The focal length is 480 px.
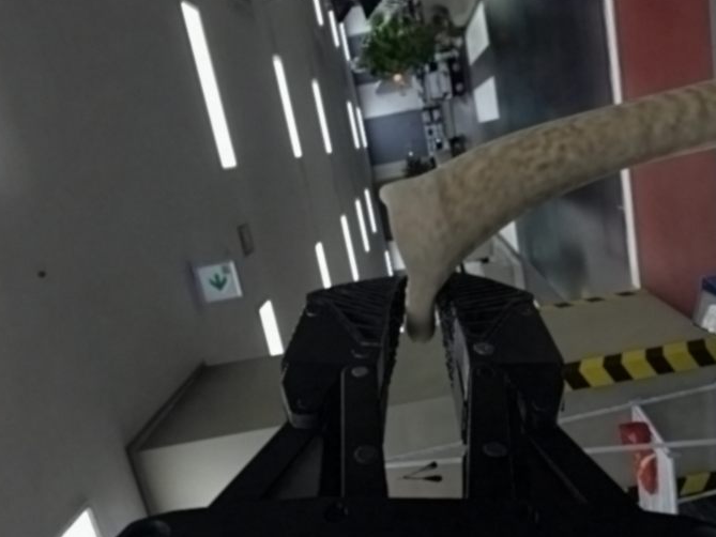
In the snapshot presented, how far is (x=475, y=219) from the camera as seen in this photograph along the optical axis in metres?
0.130

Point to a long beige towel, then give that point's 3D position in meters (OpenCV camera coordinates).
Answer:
(486,178), at (0.036, -0.025, 0.128)

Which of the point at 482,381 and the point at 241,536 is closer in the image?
the point at 241,536

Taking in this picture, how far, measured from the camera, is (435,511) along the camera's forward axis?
2.49 inches

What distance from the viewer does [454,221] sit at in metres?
0.131

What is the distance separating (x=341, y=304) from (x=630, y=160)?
3.65 inches

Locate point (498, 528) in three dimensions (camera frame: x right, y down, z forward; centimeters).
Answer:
(1.8, 3.2, 6.0)

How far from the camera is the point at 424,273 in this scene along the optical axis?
13.8 centimetres

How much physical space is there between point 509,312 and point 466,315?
1.3cm

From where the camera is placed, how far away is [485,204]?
129 mm

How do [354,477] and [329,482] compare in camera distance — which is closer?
[354,477]

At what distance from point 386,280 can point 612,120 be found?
9.1 centimetres

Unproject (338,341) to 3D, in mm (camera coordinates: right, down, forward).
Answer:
(-4, 19, 129)

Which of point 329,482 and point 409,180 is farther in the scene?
point 409,180

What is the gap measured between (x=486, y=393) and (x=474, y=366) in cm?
1.2

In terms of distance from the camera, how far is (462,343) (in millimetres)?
127

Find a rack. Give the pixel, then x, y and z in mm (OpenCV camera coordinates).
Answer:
(655,445), at (1104, 649, 1699)

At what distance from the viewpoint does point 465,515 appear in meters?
0.062

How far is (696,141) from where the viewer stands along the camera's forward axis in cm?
12.1
